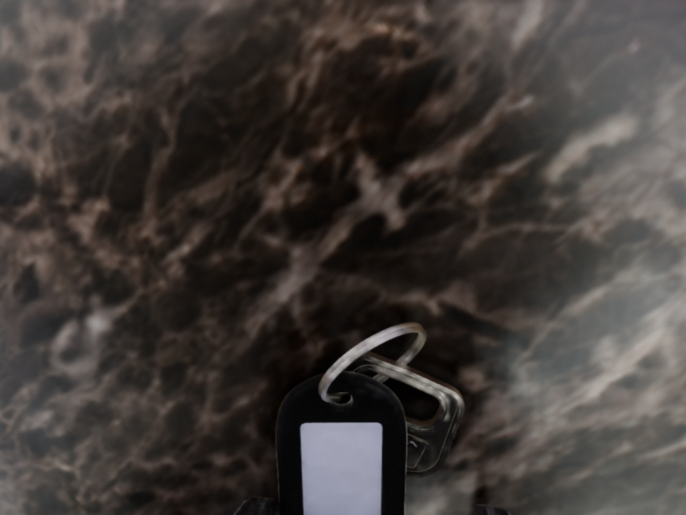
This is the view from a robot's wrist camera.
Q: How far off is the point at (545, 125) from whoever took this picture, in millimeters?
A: 77 millimeters
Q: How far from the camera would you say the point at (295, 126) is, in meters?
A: 0.079 meters
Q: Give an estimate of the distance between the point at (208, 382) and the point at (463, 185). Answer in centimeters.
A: 5.4 centimeters
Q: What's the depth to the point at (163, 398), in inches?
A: 3.6 inches
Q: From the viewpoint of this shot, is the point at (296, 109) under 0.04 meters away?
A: No
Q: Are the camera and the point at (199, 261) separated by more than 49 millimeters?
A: Yes
